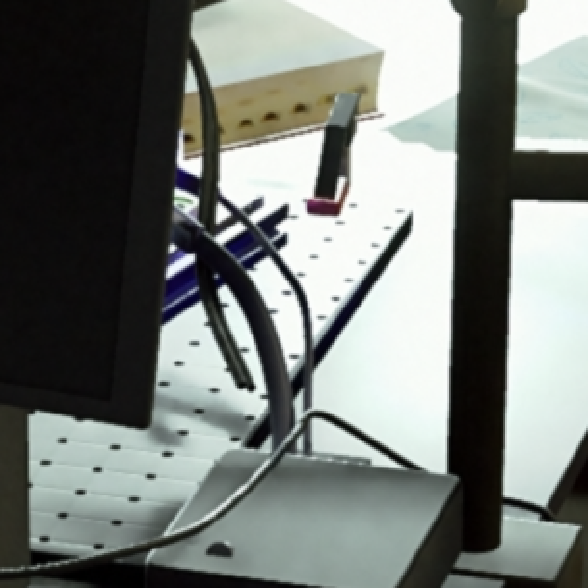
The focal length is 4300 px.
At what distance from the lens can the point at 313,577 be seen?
1824mm

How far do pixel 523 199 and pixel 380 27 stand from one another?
1027 mm

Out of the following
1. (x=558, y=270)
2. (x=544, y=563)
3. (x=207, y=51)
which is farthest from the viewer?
(x=207, y=51)

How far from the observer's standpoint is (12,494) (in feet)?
6.097

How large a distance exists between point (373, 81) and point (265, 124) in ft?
0.265

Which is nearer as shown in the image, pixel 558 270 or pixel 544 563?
pixel 544 563

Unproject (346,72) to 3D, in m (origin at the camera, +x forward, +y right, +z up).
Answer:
(2.688, 0.032, 0.138)

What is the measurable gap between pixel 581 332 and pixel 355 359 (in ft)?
0.391

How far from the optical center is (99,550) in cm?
190.2

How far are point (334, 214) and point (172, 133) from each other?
571mm

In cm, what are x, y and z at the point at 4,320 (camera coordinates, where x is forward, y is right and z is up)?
(172.9, -11.6, -1.1)

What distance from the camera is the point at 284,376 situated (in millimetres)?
2018

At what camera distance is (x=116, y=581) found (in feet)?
6.216

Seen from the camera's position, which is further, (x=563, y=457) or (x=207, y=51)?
(x=207, y=51)

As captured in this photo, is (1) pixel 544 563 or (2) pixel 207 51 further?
(2) pixel 207 51

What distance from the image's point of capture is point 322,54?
2.686 metres

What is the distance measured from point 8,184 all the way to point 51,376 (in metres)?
0.079

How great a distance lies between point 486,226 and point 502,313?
0.142 feet

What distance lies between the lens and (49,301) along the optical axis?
172.3 centimetres

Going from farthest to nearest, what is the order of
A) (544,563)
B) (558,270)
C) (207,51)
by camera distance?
(207,51) > (558,270) > (544,563)

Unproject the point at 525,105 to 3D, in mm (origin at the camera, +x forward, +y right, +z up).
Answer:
(2733, 146, 120)

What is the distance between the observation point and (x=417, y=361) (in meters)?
2.130

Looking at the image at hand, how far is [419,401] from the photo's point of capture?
82.07 inches
